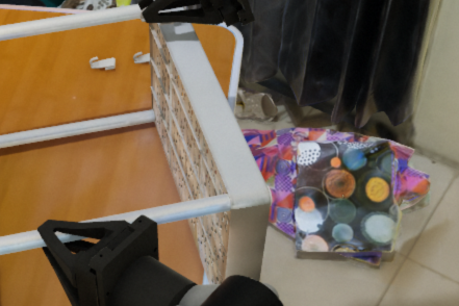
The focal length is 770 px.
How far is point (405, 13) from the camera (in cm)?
165.4
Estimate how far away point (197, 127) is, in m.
0.76
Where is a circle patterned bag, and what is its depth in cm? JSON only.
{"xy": [363, 183], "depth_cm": 175.7}
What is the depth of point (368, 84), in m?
1.75
